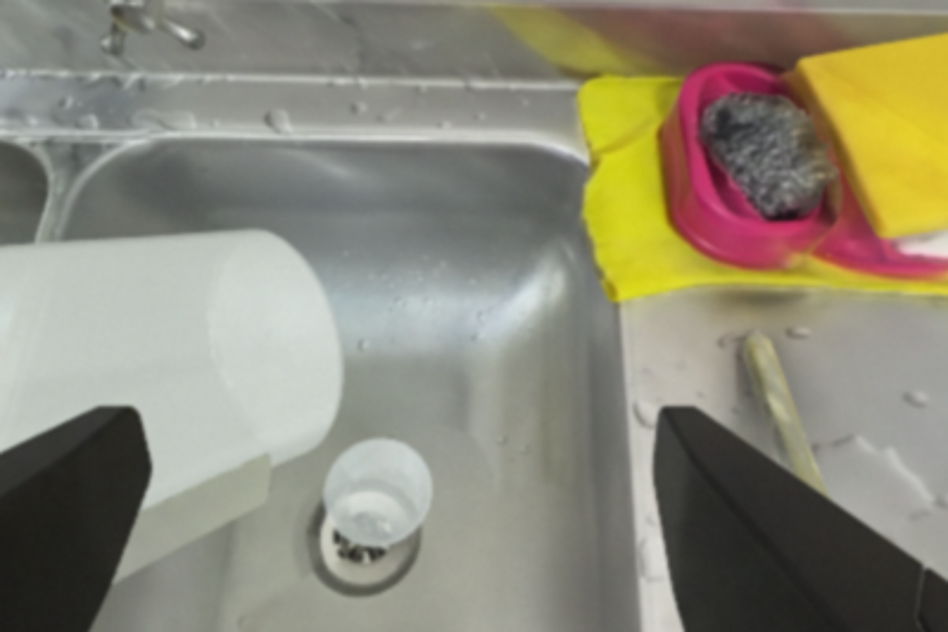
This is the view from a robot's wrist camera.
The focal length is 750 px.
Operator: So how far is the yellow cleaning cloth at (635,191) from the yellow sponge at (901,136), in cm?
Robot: around 14.0 centimetres
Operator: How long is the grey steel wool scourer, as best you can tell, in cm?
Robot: around 8.1 centimetres
